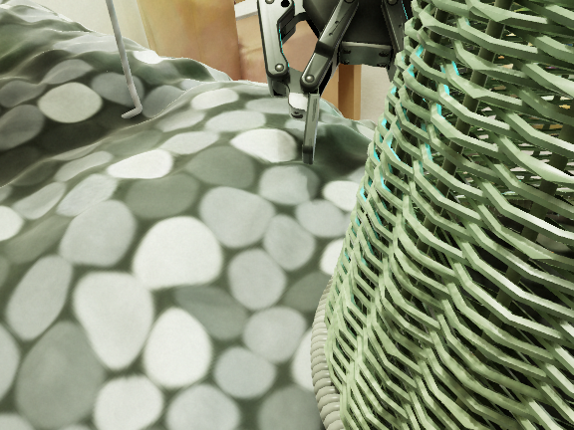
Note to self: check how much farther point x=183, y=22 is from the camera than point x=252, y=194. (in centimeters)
Depth difference is 118.9 cm.

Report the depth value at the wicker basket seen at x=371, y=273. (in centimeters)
That's 18.0 cm.

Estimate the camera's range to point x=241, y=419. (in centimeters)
24.1 cm or so.

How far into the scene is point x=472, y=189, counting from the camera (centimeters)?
Point x=472, y=189 sits about 13.3 cm away.

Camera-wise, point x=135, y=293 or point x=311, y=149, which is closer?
Closer: point x=135, y=293

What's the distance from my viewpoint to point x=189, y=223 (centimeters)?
Somewhere near 31.0 cm.

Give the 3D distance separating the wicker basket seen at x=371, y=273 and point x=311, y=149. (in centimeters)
15.3 cm

